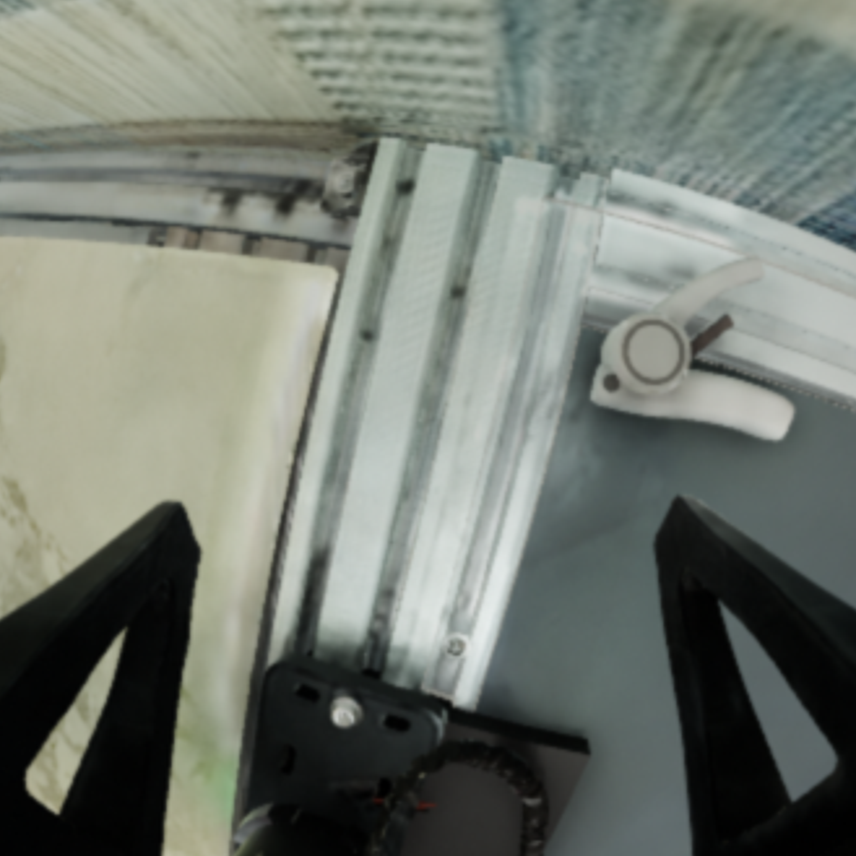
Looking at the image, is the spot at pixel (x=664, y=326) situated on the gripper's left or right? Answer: right
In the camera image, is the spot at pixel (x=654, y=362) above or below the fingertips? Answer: above
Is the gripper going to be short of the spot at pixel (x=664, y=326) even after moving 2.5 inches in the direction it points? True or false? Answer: true
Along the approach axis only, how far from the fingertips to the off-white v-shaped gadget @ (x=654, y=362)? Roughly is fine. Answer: approx. 8 centimetres
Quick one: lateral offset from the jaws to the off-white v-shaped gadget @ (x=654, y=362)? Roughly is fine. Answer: right: 7 centimetres
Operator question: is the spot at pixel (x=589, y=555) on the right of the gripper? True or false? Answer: true
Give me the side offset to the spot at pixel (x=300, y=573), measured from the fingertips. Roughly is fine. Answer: left: 5 centimetres
